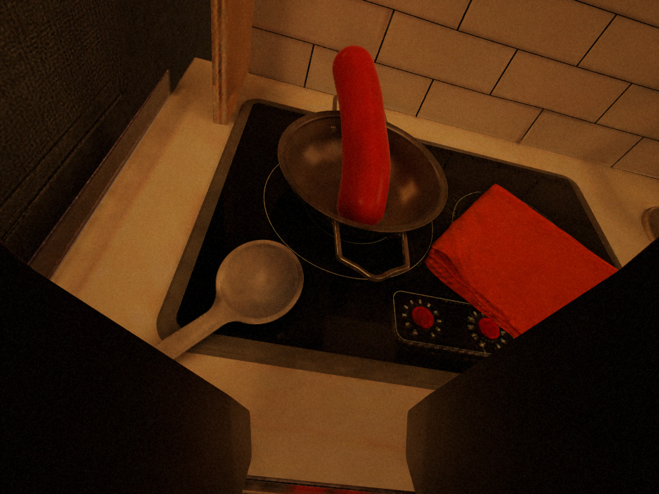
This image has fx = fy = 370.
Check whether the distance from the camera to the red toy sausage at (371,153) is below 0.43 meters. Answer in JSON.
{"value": true}
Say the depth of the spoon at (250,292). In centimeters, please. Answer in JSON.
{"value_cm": 17.0}
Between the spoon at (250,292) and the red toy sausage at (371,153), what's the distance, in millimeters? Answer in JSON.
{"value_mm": 96}
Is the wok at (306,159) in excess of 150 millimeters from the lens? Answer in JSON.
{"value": true}
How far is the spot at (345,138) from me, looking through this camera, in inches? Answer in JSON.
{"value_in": 8.1}
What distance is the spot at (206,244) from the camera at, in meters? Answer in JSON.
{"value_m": 0.184}
